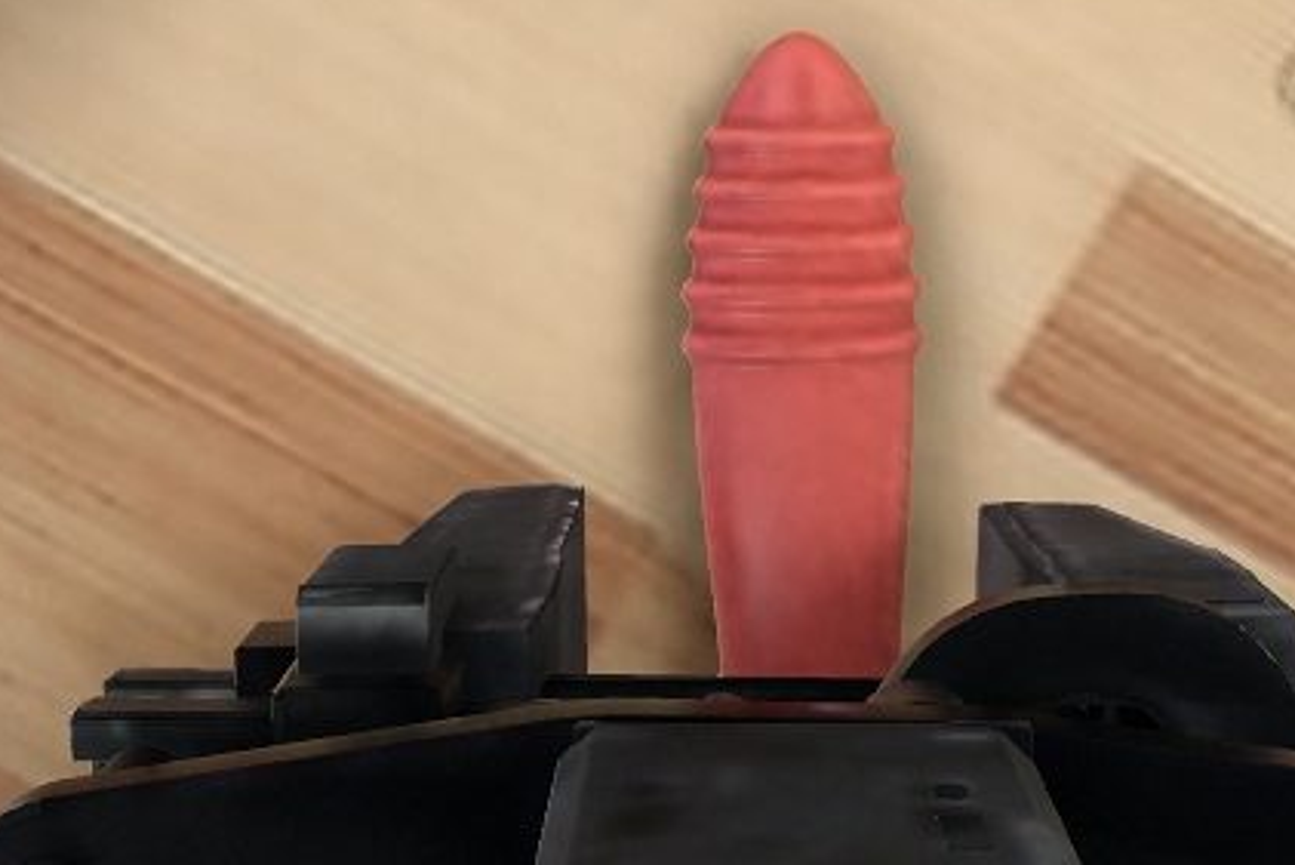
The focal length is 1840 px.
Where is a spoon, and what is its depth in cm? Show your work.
Location: (776, 167)
Edges: (689, 354), (916, 354)
Span in pixels = 916 - 689 = 227 px
Real span: about 2.2 cm
Distance = focal length * real span / span in pixels = 1840 * 2.2 / 227 = 17.8 cm
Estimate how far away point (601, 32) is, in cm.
18.9
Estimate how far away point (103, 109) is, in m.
0.191
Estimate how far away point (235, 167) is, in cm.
19.2
